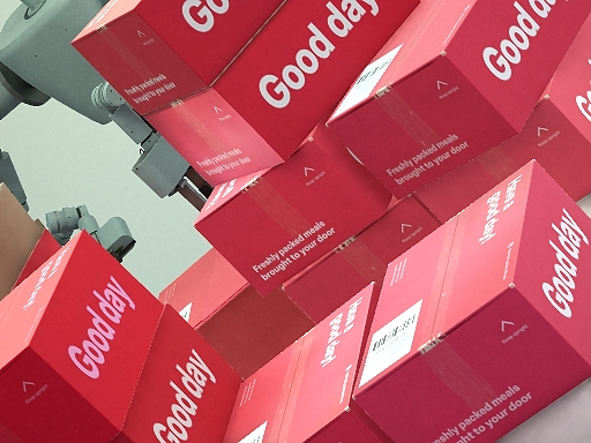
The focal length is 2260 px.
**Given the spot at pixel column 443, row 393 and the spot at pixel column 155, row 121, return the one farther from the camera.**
spot at pixel column 155, row 121

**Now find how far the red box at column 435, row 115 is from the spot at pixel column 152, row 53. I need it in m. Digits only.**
0.50

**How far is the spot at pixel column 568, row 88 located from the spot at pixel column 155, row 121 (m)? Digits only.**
0.76

